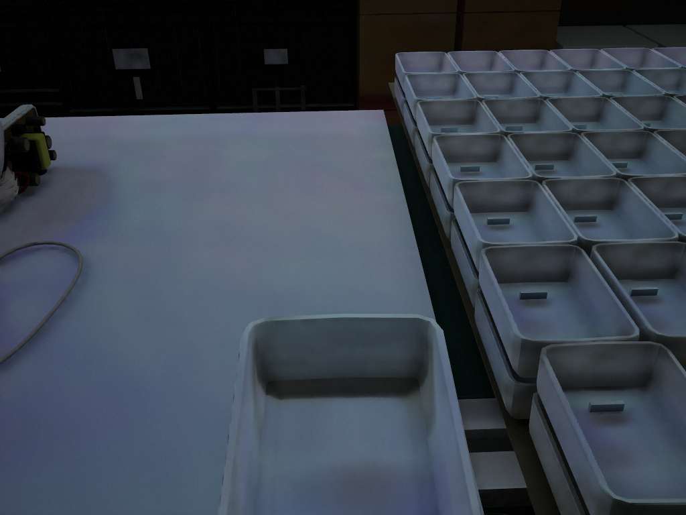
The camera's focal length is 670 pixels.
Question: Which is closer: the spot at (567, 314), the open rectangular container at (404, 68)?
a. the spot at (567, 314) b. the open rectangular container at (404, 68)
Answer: a. the spot at (567, 314)

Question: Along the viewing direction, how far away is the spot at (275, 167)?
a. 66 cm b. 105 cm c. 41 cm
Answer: c. 41 cm

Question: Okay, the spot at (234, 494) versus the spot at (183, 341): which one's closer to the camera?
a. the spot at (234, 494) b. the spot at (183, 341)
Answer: a. the spot at (234, 494)

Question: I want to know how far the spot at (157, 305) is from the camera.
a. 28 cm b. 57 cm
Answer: a. 28 cm

